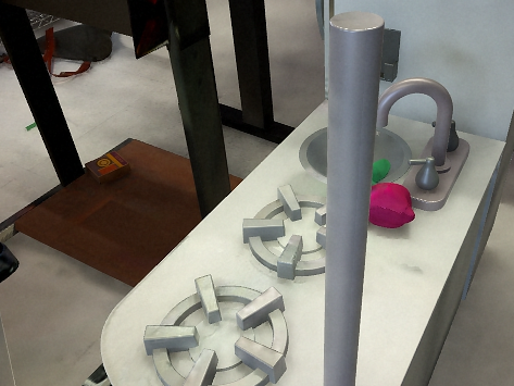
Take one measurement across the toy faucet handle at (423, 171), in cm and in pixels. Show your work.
Real size ≈ 4.4 cm
Edge pixels: (420, 158), (428, 191)
Apparent size = √((428 − 420)² + (191 − 158)²) = 34 px
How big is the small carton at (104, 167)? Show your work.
Real size ≈ 9.0 cm
Edge pixels: (91, 174), (124, 159)
Apparent size = √((124 − 91)² + (174 − 159)²) = 36 px
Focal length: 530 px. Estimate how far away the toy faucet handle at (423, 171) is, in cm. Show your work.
Depth = focal length × real size ÷ apparent size = 530 × 4.4 ÷ 34 = 68.6 cm
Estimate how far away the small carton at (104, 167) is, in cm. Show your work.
Depth = focal length × real size ÷ apparent size = 530 × 9.0 ÷ 36 = 132.5 cm
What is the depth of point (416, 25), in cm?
74.9
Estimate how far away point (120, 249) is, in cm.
118.4
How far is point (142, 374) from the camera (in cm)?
50.0
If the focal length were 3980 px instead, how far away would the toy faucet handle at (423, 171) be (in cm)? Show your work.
Depth = focal length × real size ÷ apparent size = 3980 × 4.4 ÷ 34 = 515.1 cm
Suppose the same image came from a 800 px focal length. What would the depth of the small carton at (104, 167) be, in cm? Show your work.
Depth = focal length × real size ÷ apparent size = 800 × 9.0 ÷ 36 = 200.0 cm
